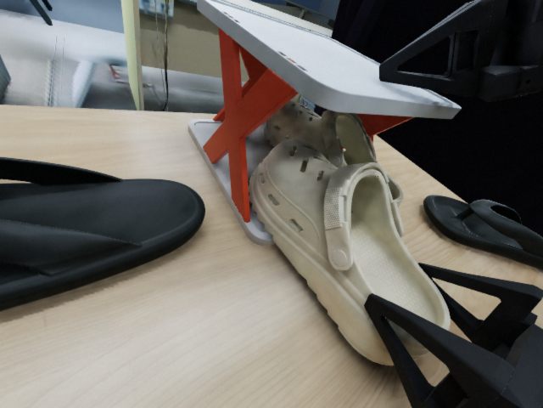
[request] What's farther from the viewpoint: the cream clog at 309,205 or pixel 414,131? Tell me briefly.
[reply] Pixel 414,131 lies farther out.
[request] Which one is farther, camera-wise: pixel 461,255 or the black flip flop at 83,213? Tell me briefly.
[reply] Pixel 461,255 sits farther back.
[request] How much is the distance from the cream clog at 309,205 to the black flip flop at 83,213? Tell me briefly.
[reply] Just about 20.1 cm.
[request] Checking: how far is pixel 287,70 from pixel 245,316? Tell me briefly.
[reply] approx 20.0 cm
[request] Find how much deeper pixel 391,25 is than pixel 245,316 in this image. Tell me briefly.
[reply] I'd say 104.6 cm.
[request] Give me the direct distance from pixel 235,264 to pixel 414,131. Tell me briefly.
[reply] That's roughly 154.4 cm.
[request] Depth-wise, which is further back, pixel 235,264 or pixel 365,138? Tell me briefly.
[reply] The farther one is pixel 365,138.
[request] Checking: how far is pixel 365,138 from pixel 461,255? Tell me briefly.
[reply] Roughly 24.3 cm in a straight line.
